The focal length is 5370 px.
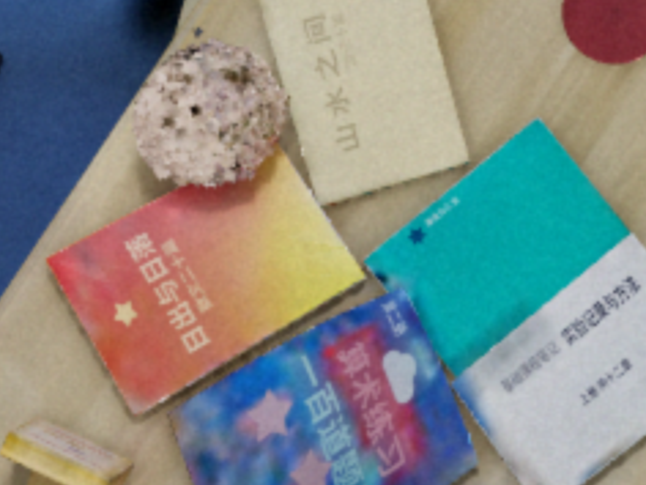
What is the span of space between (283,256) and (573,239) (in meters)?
0.246

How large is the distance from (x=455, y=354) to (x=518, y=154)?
17.8cm

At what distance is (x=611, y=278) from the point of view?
4548 millimetres

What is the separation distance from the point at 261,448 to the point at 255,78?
1.036ft

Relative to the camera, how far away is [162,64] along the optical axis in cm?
448.3

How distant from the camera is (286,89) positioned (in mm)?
4472

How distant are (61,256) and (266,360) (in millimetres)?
196

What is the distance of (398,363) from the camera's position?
4544 mm

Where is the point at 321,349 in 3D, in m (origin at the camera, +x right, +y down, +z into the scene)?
(-0.001, 0.090, 4.551)

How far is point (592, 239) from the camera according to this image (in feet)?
14.938

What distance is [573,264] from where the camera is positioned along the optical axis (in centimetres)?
455.3

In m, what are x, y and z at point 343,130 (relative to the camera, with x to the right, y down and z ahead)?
(0.017, -0.095, 4.571)

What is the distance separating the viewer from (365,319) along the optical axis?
179.22 inches

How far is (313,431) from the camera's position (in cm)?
453.9
